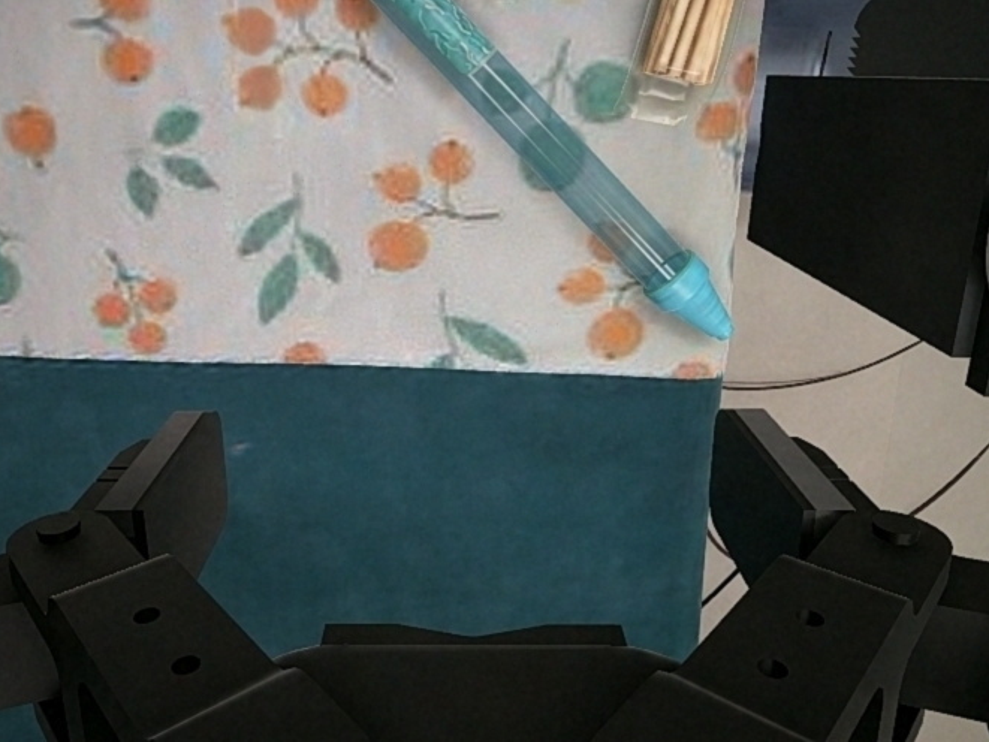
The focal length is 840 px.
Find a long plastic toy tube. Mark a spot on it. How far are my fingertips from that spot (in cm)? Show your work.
Where the fingertips would meet: at (465, 445), depth: about 15.4 cm
Long plastic toy tube: at (533, 135), depth: about 38.5 cm
Ahead = object depth - fingertip depth = 38.5 - 15.4 = 23.1 cm
Right of the fingertips: about 4.1 cm
Down from the fingertips: about -10.5 cm
Total distance = sqrt(ahead^2 + right^2 + down^2) = sqrt(23.1^2 + 4.1^2 + (-10.5)^2) = 25.7 cm
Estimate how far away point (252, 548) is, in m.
0.482
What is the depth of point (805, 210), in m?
0.625
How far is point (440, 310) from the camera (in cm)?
43.9
